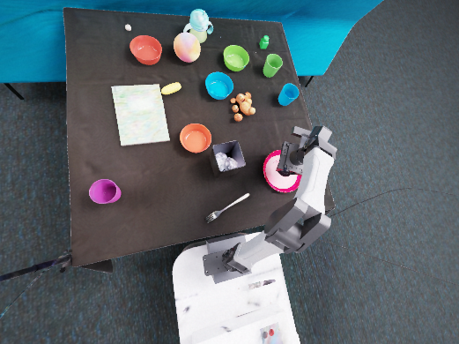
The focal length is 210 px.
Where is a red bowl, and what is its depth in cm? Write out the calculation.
Position in the image: (145, 54)
Opposite edges: (135, 38), (158, 60)
Span in the image = sqrt((158 - 135)**2 + (60 - 38)**2) = 32 px
Actual span ~ 12.6 cm
Distance from the camera = focal length * actual span / span in the image = 210 * 12.6 / 32 = 82.7 cm
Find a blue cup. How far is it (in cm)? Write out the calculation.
Position in the image: (289, 93)
Opposite edges: (279, 102), (295, 86)
Span in the image = sqrt((295 - 279)**2 + (102 - 86)**2) = 23 px
Actual span ~ 9.8 cm
Distance from the camera = focal length * actual span / span in the image = 210 * 9.8 / 23 = 89.5 cm
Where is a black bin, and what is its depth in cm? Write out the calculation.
Position in the image: (233, 145)
Opposite edges: (222, 142), (231, 174)
Span in the image = sqrt((231 - 222)**2 + (174 - 142)**2) = 33 px
Actual span ~ 12.3 cm
Distance from the camera = focal length * actual span / span in the image = 210 * 12.3 / 33 = 78.3 cm
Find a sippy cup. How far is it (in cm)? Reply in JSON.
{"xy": [201, 37], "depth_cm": 92.9}
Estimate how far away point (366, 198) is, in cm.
168.0
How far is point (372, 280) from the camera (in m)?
1.524
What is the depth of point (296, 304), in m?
1.345
